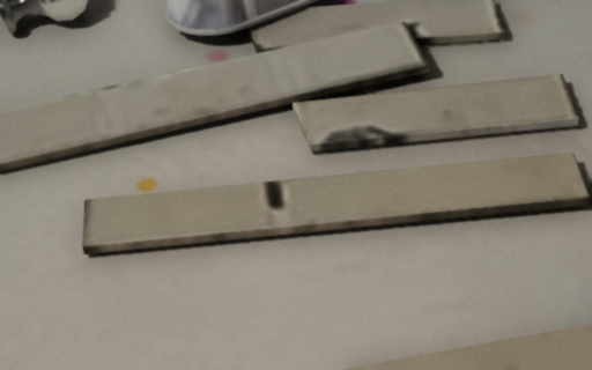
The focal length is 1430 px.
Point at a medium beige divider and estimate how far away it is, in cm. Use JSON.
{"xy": [263, 211], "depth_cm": 33.8}
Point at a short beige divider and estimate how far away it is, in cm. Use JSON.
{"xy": [382, 127], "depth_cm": 35.8}
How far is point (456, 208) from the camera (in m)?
0.335
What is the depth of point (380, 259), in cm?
33.0
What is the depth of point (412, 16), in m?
0.392
